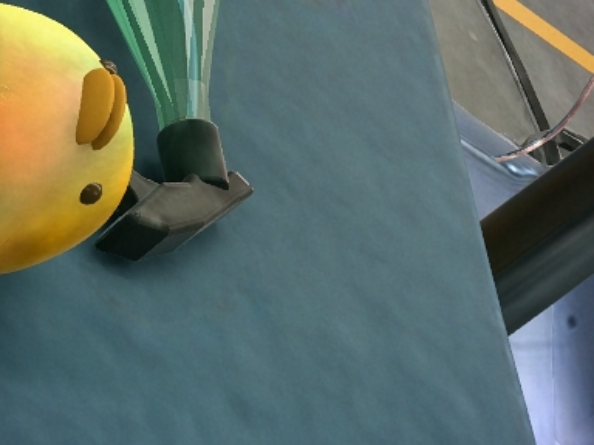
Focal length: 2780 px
What distance separates the surface at (273, 308) from the camera? Answer in a sentence.
It's roughly 42.5 inches from the lens.
In the actual world, the surface at (348, 44) is how far from the surface at (277, 232)? Tell me briefly.
roughly 7.0 inches
Between the surface at (327, 374) and the surface at (438, 153), which is at greater depth? Tell me briefly.
The surface at (438, 153), by depth.
Work out how far the surface at (115, 305) is from the surface at (327, 374). Tell me briefly.
Estimated: 4.6 inches.
Which sits further from the lens, the surface at (475, 373) or the surface at (115, 305)? Tell me briefly.
Probably the surface at (475, 373).
What's the depth of the surface at (277, 232) in this frame? Tell me briefly.
Approximately 44.0 inches.
How far is the surface at (438, 153) from the surface at (475, 373)? Tell me briefly.
About 5.5 inches.
